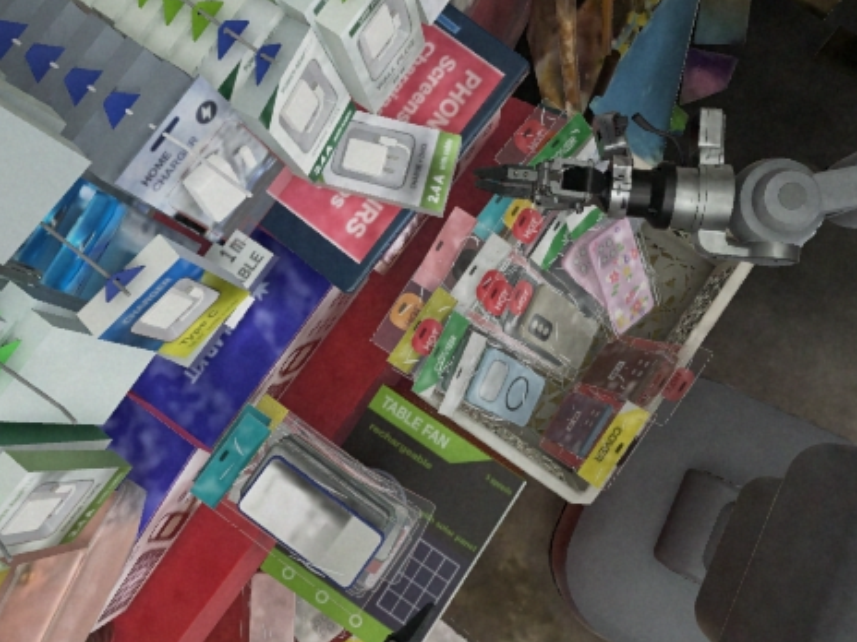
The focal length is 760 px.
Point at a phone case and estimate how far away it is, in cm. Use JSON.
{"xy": [340, 552], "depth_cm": 85.2}
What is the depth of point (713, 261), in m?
1.114
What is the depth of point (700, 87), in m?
1.784
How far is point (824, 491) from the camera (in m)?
0.687
